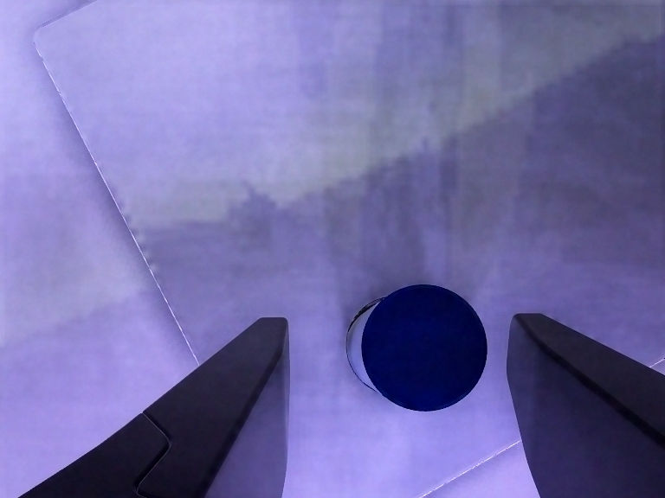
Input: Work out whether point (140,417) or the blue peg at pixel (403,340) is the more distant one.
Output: the blue peg at pixel (403,340)
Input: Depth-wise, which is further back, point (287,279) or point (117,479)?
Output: point (287,279)
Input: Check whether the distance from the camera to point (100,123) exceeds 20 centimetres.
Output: no
